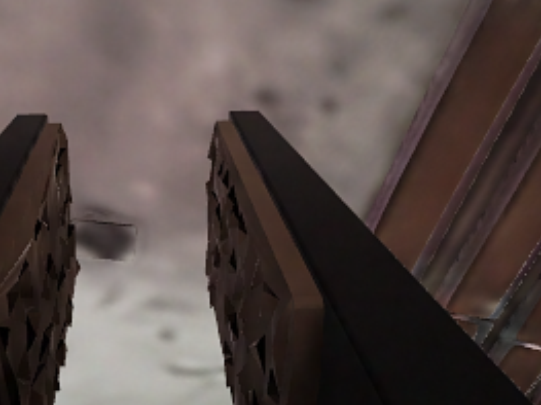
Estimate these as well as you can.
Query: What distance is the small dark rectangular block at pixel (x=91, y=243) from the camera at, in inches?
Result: 4.7 inches
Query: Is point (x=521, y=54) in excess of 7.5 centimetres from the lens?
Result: Yes
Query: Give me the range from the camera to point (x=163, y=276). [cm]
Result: 12.8 centimetres
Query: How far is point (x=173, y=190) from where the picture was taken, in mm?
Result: 121 millimetres
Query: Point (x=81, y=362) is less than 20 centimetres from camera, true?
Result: Yes
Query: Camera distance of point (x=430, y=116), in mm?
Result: 127 millimetres
